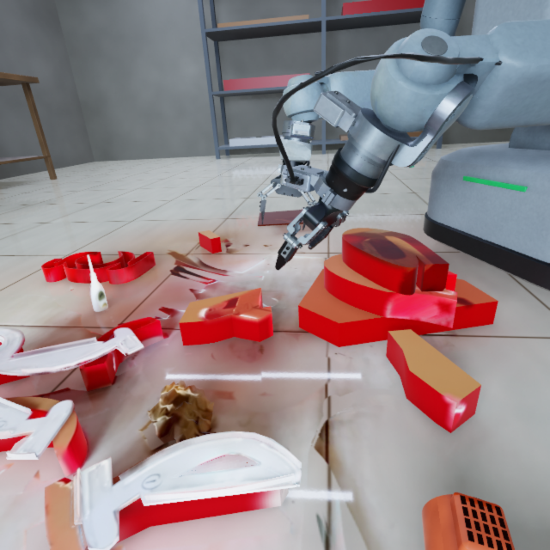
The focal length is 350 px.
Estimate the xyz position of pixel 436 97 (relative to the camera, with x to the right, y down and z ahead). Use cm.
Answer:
(16.6, -18.2, 36.4)

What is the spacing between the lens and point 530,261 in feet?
2.12

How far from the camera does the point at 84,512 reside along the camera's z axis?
31.1 centimetres

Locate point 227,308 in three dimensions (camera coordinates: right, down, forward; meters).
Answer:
(-0.086, 0.061, 0.639)

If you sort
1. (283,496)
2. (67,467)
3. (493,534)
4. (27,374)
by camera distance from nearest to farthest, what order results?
(493,534) → (283,496) → (67,467) → (27,374)

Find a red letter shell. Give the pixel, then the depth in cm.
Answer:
[126, 271], 88.6 cm

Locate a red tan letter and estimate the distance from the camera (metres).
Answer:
(214, 321), 0.610 metres

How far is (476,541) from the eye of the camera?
24.6 cm

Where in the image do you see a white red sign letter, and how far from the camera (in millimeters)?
[149, 478], 337 millimeters

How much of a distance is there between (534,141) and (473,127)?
0.43m

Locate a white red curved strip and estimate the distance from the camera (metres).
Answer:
(44, 363), 0.521 metres

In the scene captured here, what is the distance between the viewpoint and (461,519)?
0.854 feet

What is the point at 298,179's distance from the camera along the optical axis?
497 mm

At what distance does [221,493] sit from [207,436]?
63 millimetres

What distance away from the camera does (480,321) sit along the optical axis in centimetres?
62.3

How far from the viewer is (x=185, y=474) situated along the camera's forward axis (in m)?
0.34

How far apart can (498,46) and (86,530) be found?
1.950 feet

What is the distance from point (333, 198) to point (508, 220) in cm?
42.8

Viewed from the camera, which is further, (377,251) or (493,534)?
(377,251)

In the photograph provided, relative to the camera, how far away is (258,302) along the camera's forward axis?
0.66 m

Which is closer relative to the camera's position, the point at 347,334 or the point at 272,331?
the point at 347,334
